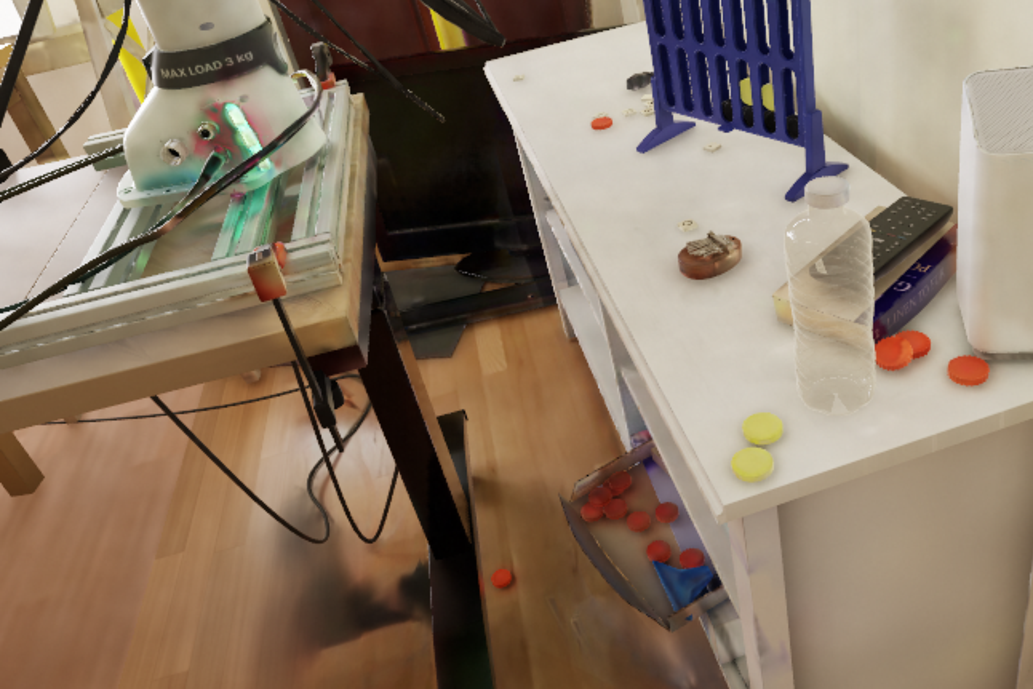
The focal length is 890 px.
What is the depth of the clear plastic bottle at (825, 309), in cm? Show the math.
Physical size ≈ 6.0 cm
Edges: (791, 312), (872, 307)
Apparent size = √((872 - 791)² + (312 - 307)²) = 81 px
Distance from the camera = focal length · physical size / apparent size = 890 · 6.0 / 81 = 65.9 cm
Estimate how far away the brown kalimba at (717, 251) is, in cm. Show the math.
Physical size ≈ 7.2 cm
Edges: (679, 270), (740, 240)
Apparent size = √((740 - 679)² + (270 - 240)²) = 68 px
Distance from the camera = focal length · physical size / apparent size = 890 · 7.2 / 68 = 94.2 cm
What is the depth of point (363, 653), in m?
1.368
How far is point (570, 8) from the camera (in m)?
2.588
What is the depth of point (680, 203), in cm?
107.5
